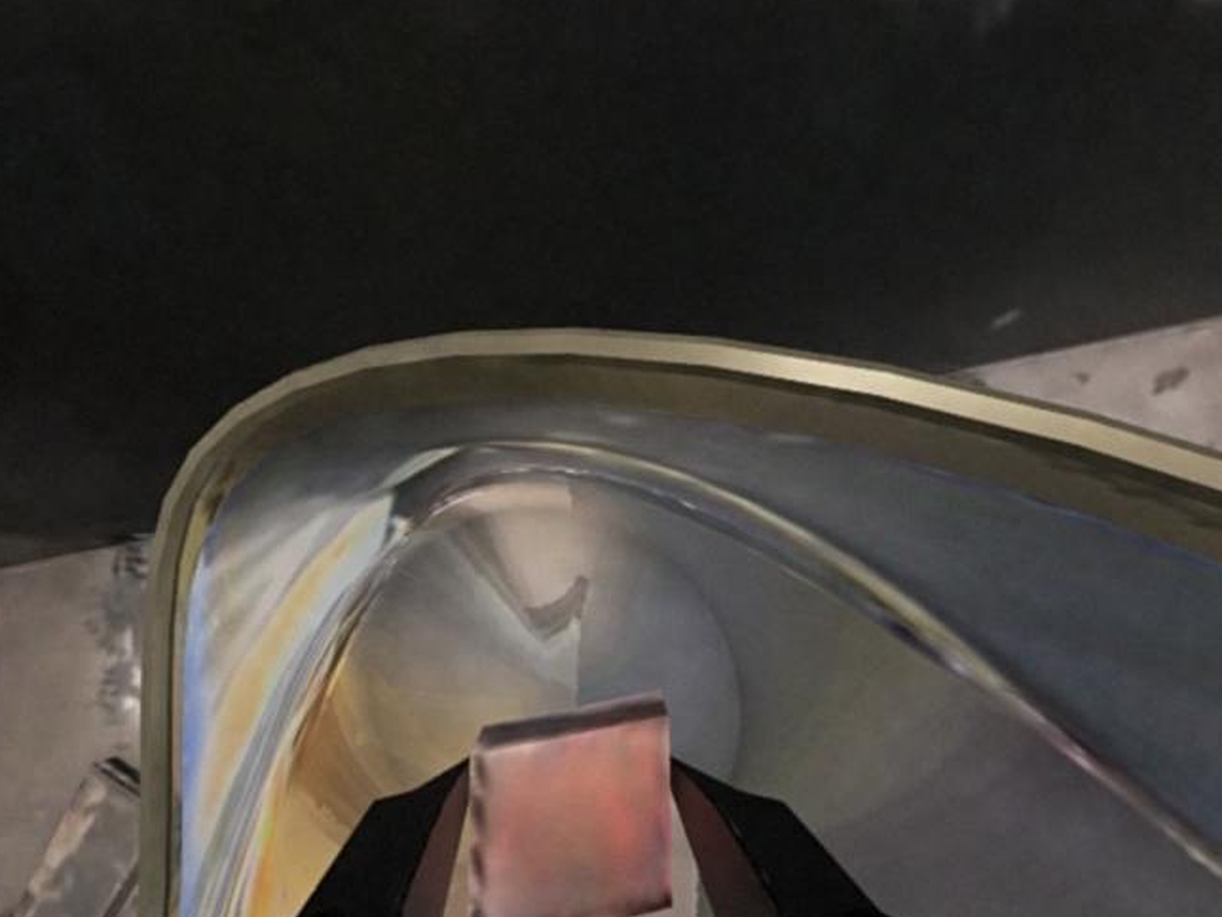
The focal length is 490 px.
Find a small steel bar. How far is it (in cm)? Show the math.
Location: (78, 893)
Edge pixels: (40, 863), (126, 908)
Apparent size = sqrt((126 - 40)**2 + (908 - 863)**2) = 97 px
True size ~ 4.7 cm
Depth = focal length * true size / apparent size = 490 * 4.7 / 97 = 23.7 cm
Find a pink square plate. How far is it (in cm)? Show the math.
Location: (606, 842)
Edge pixels: (468, 825), (671, 821)
Apparent size = sqrt((671 - 468)**2 + (825 - 821)**2) = 203 px
True size ~ 4.4 cm
Depth = focal length * true size / apparent size = 490 * 4.4 / 203 = 10.6 cm
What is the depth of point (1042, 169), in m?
0.148
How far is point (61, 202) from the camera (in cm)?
10.5
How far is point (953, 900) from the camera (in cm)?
9.0
